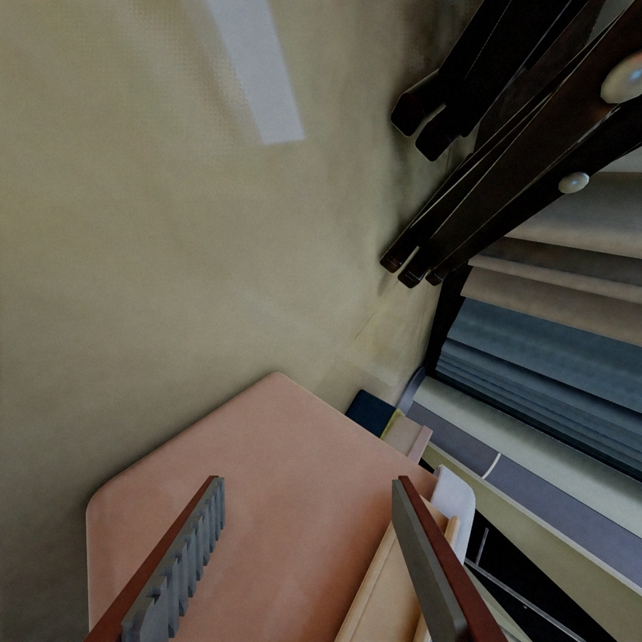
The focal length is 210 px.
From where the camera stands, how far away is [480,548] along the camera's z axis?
73.8cm

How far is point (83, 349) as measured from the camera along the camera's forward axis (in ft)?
0.350

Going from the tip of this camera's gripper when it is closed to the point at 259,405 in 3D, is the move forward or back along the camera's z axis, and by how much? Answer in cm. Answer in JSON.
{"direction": "forward", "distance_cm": 9.9}

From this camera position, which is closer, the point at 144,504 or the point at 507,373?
the point at 144,504

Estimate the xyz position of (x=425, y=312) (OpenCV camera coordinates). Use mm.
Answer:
(347, -28, 706)

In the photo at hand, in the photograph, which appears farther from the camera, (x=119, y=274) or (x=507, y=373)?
(x=507, y=373)

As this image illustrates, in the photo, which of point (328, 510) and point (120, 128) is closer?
point (120, 128)

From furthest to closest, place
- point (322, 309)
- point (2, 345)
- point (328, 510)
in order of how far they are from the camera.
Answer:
point (322, 309) → point (328, 510) → point (2, 345)

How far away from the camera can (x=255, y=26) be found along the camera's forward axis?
0.108 meters

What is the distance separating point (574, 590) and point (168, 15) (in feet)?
5.977

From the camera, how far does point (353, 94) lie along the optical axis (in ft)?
0.550

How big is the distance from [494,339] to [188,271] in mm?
842

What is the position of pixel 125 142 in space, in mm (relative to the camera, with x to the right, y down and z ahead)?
(-84, -77, 91)

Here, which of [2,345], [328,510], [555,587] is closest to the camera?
[2,345]

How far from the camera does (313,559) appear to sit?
0.107 meters

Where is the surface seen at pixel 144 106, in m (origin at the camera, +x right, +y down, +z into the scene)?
(-0.076, -0.092, 0.091)

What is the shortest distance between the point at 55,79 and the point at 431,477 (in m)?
0.258

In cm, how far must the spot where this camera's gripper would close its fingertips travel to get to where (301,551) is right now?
5.1

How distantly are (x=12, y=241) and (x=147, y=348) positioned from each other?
0.068 m

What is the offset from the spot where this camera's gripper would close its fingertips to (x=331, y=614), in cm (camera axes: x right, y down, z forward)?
(1.0, 5.5, 0.6)

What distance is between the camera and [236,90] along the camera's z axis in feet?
0.368

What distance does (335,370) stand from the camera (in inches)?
13.61

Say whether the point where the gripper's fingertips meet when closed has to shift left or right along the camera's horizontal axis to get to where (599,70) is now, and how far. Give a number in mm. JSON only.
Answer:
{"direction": "right", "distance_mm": 163}

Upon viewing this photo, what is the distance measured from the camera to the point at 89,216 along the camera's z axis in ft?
0.301

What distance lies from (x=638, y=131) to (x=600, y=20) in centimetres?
39.1

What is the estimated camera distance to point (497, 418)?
0.903 m

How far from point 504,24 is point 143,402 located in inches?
14.44
